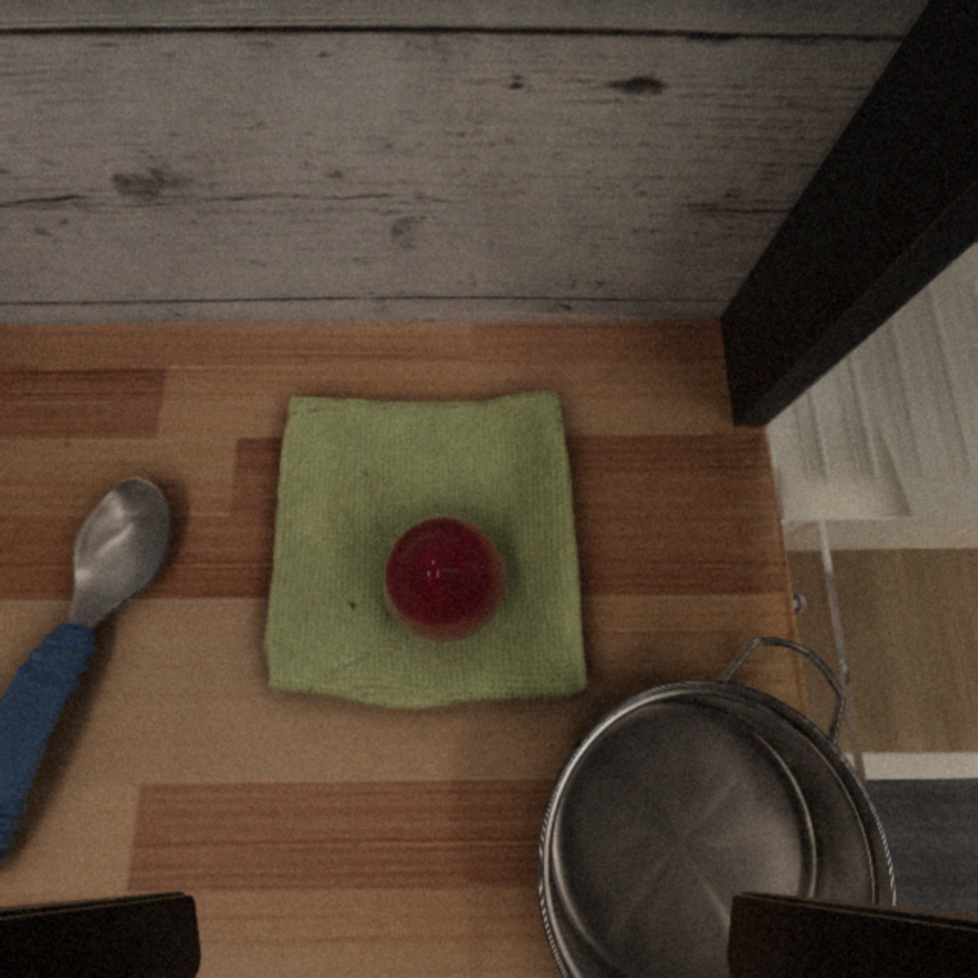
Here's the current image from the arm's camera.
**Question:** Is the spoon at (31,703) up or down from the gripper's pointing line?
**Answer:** down

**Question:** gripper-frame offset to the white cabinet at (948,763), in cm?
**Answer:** right: 23.7, down: 12.5 and forward: 21.1

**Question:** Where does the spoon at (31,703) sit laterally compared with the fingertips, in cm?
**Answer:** left: 14.0

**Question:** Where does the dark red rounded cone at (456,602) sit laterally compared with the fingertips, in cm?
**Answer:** left: 0.6

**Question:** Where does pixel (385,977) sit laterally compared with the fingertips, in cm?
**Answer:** left: 2.8

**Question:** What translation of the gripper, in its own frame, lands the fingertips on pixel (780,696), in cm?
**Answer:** right: 10.3, down: 3.7 and forward: 12.3

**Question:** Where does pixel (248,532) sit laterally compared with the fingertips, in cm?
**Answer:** left: 8.4

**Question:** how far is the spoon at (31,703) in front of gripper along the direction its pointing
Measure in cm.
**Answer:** 10.6

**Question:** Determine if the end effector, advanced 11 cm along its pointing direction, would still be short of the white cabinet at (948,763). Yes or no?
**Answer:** Yes

